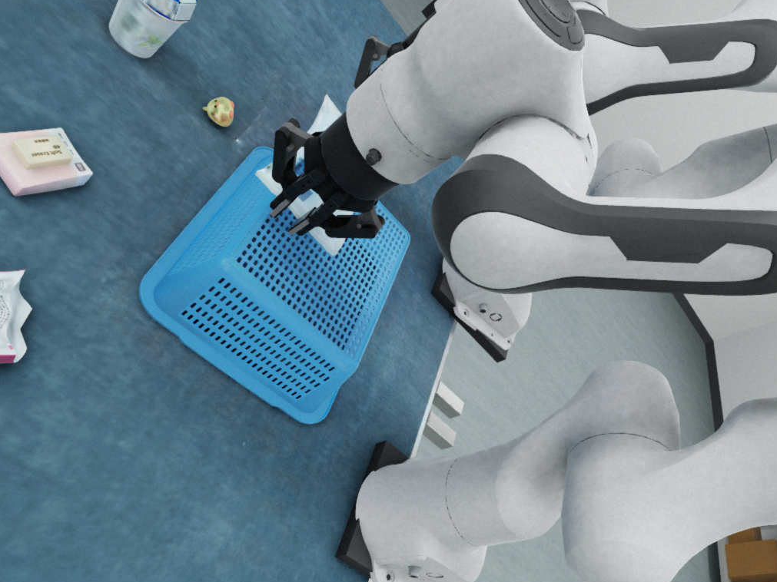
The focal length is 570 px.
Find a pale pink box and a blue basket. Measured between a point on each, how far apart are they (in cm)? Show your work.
Pale pink box: pixel (13, 180), depth ≈ 53.3 cm
Blue basket: pixel (210, 256), depth ≈ 60.0 cm
Difference in the image plane ≈ 16.7 cm
Depth difference = 60.0 − 53.3 = 6.7 cm
Distance = √(difference in the image plane² + depth difference²) = √(16.7² + 6.7²) = 18.0 cm
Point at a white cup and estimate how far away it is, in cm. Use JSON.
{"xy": [135, 38], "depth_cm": 67.5}
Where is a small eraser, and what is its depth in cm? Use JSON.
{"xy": [32, 153], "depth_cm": 53.7}
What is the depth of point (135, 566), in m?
0.528
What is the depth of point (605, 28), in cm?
54.8
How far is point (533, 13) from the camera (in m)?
0.357
